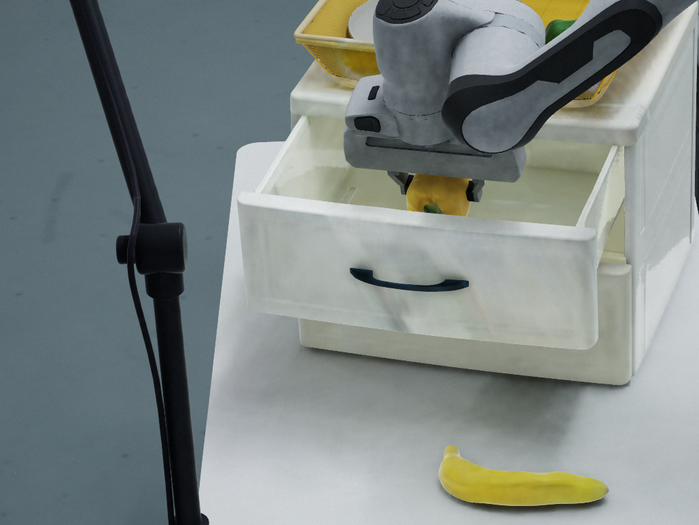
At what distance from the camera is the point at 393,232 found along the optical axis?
289.8cm

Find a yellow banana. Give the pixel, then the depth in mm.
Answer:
(489, 482), 2918 mm

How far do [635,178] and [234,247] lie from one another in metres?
0.65

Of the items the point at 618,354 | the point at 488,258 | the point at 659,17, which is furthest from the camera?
the point at 618,354

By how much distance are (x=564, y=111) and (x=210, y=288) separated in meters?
1.92

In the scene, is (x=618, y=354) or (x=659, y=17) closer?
(x=659, y=17)

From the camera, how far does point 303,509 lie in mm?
2953

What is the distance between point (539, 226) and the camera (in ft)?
9.40

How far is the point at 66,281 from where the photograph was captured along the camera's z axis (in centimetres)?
491.0

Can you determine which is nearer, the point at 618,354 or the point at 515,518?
the point at 515,518

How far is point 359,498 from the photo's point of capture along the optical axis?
2966 millimetres

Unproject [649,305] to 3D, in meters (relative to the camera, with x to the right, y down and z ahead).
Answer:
(0.353, 0.051, 3.181)

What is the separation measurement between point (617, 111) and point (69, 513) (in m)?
1.57

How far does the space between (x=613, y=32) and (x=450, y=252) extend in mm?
332

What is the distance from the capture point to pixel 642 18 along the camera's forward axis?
8.824ft

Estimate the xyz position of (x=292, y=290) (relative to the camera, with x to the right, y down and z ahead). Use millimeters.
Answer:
(-63, 31, 2989)

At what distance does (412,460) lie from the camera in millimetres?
3024

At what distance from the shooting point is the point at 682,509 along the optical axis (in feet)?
9.56
